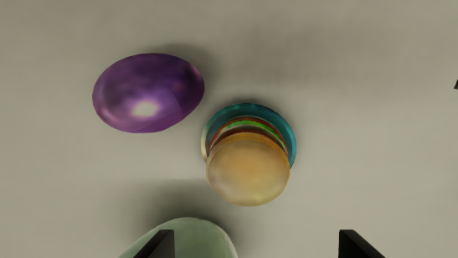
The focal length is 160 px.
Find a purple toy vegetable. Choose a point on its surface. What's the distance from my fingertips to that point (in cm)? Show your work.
Where the fingertips would meet: at (256, 232), depth ≈ 9.6 cm
Purple toy vegetable: at (166, 78), depth ≈ 11.0 cm
Ahead = object depth - fingertip depth = 11.0 - 9.6 = 1.4 cm
Right of the fingertips ≈ -6.1 cm
Down from the fingertips ≈ -9.8 cm
Distance = sqrt(ahead^2 + right^2 + down^2) = sqrt(1.4^2 + (-6.1)^2 + (-9.8)^2) = 11.6 cm
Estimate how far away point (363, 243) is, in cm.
7.0
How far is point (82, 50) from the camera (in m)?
0.151
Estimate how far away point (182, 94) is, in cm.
11.9
